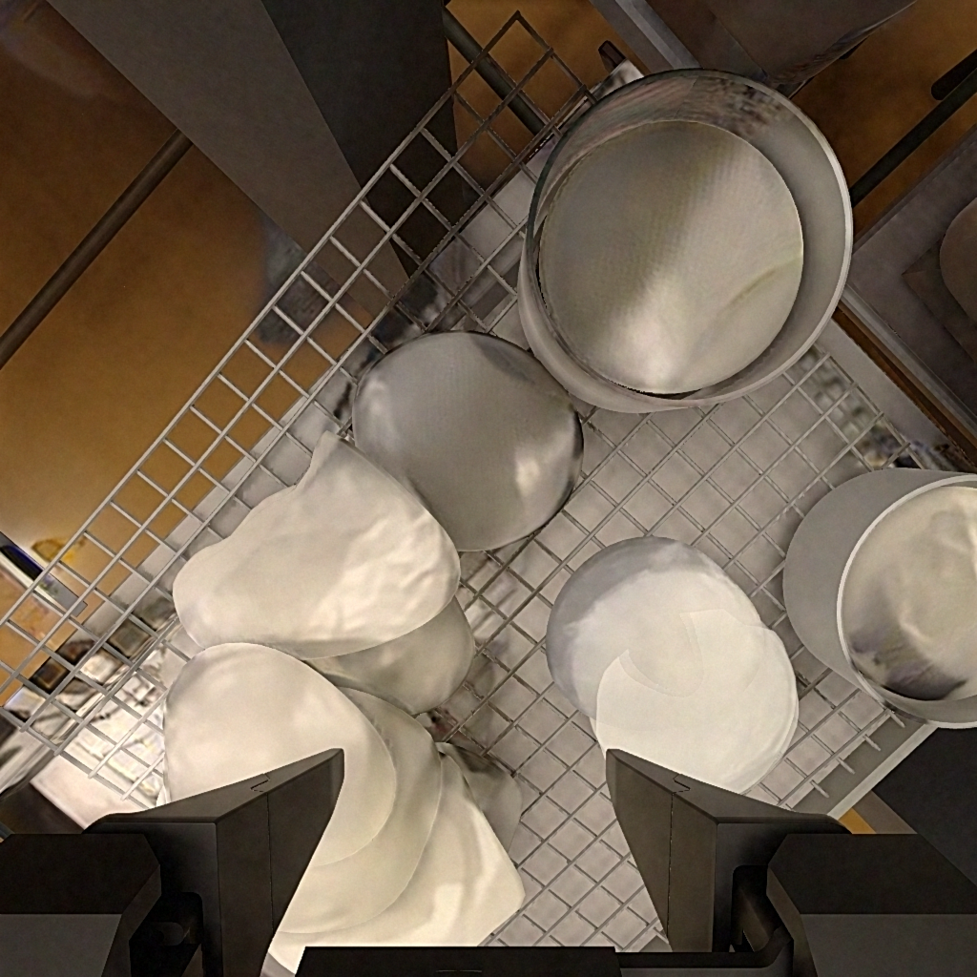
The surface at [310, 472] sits 0.167 metres from the gripper's fingertips.
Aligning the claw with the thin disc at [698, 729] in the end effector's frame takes 0.135 metres to the right and 0.076 metres down.
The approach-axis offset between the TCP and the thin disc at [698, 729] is 0.157 metres.
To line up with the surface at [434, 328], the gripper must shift left.
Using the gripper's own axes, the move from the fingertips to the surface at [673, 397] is 0.110 metres to the right, 0.128 metres up and 0.148 metres forward.
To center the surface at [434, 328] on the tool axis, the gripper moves 0.027 metres to the left and 0.168 metres up.
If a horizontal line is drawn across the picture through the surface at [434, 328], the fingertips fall below it.
